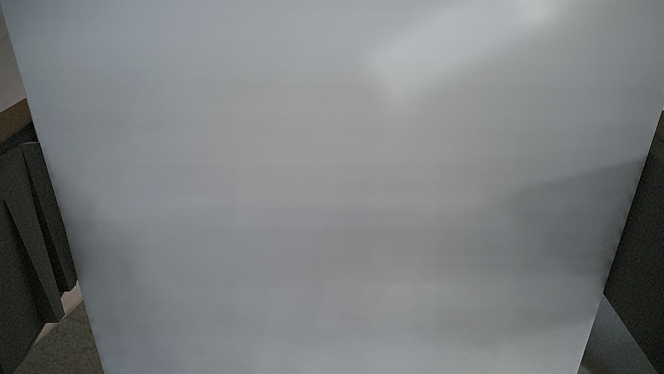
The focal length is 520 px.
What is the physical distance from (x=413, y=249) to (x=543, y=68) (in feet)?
0.08

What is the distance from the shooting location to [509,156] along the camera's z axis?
5.5cm

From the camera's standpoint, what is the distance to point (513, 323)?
6.6 cm

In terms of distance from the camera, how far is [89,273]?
0.208ft

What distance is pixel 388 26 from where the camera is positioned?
0.161 feet

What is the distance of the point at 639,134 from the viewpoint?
5.4 cm

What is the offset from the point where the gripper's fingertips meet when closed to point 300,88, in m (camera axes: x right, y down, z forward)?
(-0.004, 0.001, -0.035)

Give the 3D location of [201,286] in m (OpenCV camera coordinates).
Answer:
(-0.016, 0.012, 0.064)

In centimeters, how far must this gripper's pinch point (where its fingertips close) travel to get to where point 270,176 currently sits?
3.3

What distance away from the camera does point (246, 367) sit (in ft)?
0.23

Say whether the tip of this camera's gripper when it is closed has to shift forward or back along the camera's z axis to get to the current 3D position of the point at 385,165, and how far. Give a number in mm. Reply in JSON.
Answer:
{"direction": "back", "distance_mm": 32}

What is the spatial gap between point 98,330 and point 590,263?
0.203ft

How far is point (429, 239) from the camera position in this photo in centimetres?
6.0

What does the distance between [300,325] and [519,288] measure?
0.091ft

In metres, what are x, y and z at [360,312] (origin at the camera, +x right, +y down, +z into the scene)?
(0.004, 0.016, 0.066)

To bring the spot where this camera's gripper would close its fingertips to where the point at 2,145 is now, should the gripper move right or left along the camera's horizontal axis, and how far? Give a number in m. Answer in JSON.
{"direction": "left", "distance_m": 0.035}

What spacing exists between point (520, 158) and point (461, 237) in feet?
0.04

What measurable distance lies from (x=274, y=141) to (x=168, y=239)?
0.059 feet

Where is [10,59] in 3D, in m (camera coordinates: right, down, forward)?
(-0.175, -0.069, 0.283)

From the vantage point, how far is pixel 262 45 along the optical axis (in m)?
0.05

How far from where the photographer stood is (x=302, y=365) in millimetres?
70

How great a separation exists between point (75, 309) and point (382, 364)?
4.456 ft
